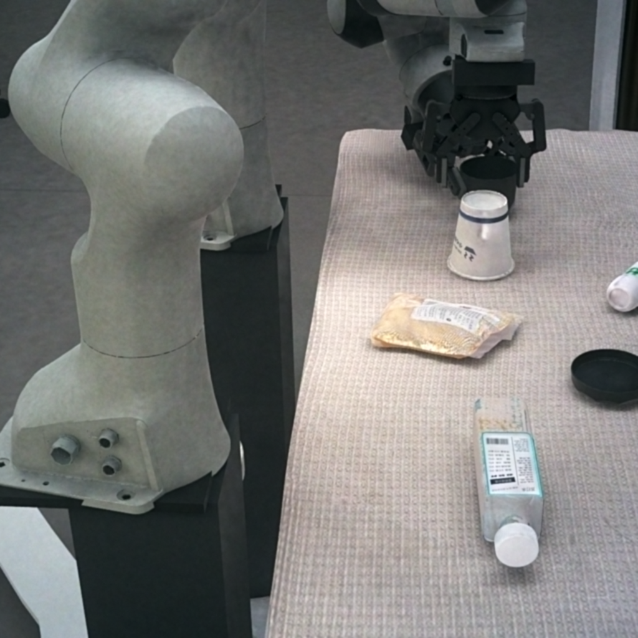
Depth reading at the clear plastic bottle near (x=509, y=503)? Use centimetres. 106.4 cm
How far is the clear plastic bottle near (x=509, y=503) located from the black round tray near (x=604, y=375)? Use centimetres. 28.4 cm
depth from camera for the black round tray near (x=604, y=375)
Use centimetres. 129.5 cm
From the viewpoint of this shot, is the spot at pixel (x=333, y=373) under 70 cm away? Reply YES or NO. NO
